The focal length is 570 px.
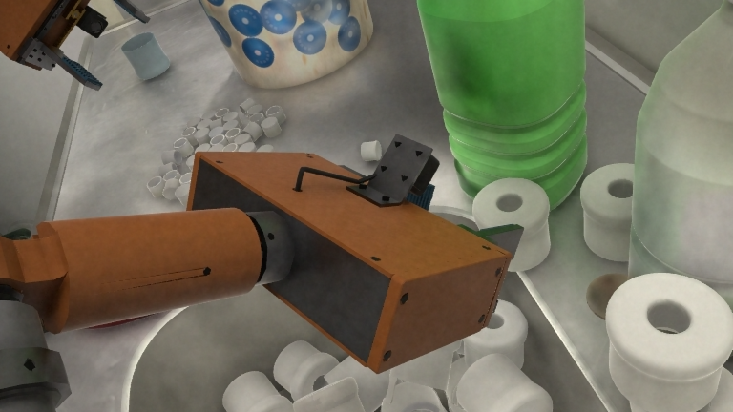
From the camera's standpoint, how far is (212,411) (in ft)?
1.912

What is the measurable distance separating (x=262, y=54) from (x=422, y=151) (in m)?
0.473

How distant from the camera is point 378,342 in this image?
229 millimetres

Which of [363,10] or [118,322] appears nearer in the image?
[118,322]

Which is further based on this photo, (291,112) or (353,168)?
(291,112)

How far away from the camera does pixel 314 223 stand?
254 mm

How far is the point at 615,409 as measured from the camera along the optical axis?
359 millimetres

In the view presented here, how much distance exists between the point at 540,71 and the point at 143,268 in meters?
0.289

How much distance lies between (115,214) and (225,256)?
49.5 centimetres

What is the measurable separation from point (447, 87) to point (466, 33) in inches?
2.23

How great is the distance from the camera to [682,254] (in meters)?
0.305

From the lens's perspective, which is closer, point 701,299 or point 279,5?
point 701,299

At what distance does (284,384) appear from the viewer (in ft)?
1.836

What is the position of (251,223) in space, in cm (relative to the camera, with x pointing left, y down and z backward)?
(5.0, 0.8, -24.6)

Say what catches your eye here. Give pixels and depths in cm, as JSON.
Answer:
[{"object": "white cap", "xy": [682, 375], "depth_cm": 26.4}]

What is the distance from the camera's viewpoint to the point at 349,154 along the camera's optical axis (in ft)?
2.034

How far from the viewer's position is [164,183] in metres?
0.662

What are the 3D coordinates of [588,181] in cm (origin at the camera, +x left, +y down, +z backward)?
(-16.7, -1.8, -42.6)
